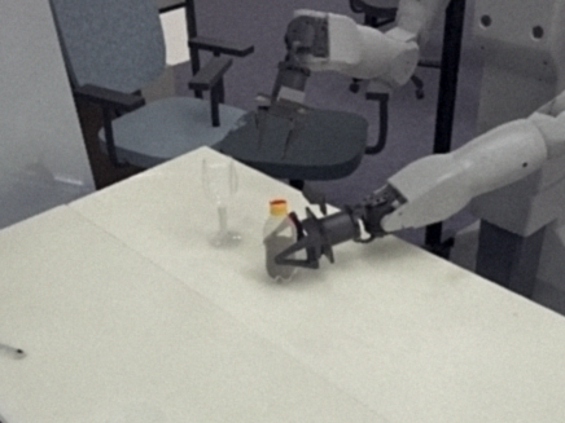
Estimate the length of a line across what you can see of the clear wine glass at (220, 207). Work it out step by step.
Physical size ≈ 18.5 cm
Edge pixels: (217, 154), (223, 248)
Apparent size = √((223 − 217)² + (248 − 154)²) = 94 px
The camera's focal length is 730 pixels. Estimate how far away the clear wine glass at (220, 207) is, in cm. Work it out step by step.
Distance = focal length × physical size / apparent size = 730 × 18.5 / 94 = 143.7 cm
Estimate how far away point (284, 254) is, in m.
1.29
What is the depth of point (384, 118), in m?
2.41
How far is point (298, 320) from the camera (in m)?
1.24
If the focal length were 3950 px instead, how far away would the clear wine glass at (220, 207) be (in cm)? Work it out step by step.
Distance = focal length × physical size / apparent size = 3950 × 18.5 / 94 = 777.4 cm
